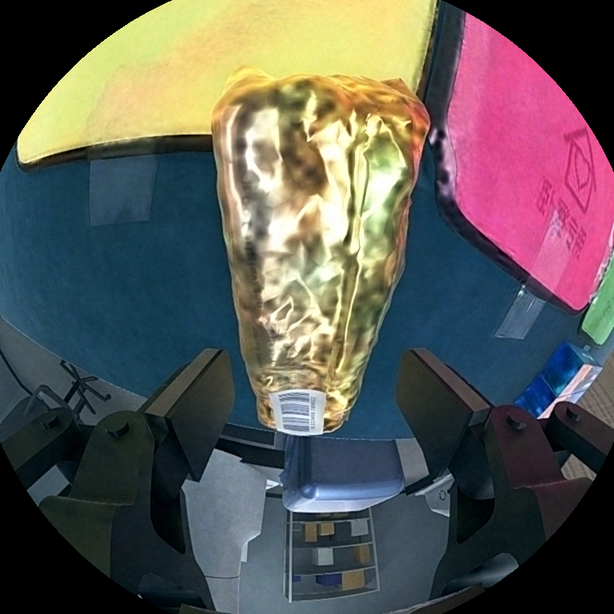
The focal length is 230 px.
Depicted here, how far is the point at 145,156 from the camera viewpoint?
78 millimetres

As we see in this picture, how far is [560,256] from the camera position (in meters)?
0.098

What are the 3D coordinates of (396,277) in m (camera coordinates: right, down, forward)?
(0.026, -0.009, 0.063)

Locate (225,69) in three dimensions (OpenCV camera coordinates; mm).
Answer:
(-36, -103, 57)

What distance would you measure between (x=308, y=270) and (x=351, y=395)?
0.205ft

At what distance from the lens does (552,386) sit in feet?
0.504

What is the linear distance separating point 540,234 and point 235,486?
1.114ft

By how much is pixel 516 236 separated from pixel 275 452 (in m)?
0.292

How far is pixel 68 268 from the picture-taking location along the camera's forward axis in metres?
0.105

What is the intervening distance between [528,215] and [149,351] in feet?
0.907

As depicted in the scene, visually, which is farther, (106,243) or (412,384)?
(106,243)

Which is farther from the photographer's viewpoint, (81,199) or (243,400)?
(243,400)

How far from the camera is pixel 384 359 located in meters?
0.146

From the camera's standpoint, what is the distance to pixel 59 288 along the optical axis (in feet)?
0.370

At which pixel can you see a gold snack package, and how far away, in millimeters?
(352,161), 42 millimeters

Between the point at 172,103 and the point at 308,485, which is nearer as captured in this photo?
the point at 172,103

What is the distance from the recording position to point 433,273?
0.373 ft

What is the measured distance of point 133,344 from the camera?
14.1 cm
